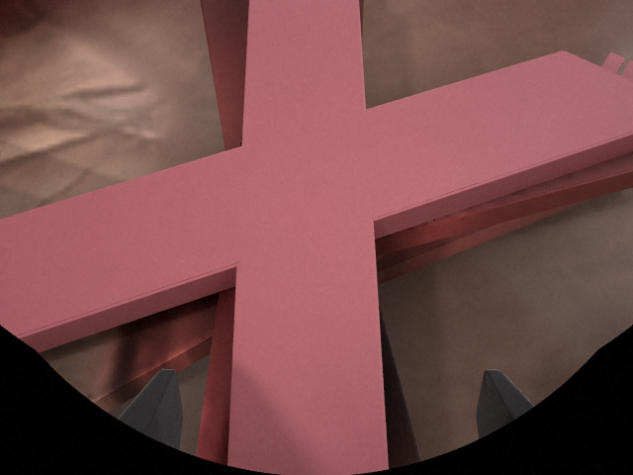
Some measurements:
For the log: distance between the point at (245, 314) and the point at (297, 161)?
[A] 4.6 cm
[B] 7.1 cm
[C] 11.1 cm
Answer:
[A] 4.6 cm
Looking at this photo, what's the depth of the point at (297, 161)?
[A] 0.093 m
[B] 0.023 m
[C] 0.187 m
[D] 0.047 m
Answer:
[C] 0.187 m
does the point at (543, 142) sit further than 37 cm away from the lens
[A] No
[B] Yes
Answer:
[A] No
